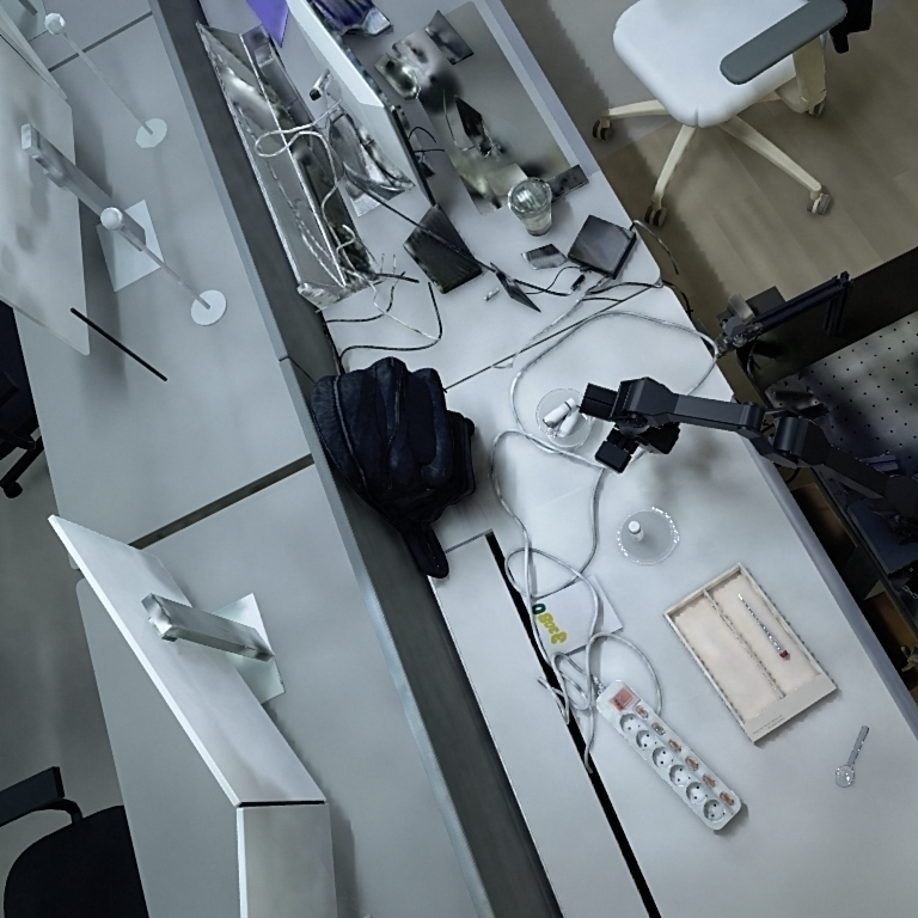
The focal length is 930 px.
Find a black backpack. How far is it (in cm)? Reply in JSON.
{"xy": [371, 434], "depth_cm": 165.7}
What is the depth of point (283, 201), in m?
2.36
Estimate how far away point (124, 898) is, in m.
2.20
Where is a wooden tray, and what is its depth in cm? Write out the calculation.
Position in the image: (713, 617)
Endpoints: (703, 585), (794, 715)
Span in pixels = √((794 − 703)² + (715 − 585)²) = 159 px
True span ≈ 28.7 cm
Depth = focal length × true span / span in pixels = 930 × 28.7 / 159 = 167.9 cm
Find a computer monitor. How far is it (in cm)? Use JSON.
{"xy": [359, 89], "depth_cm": 196.1}
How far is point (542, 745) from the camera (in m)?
1.83
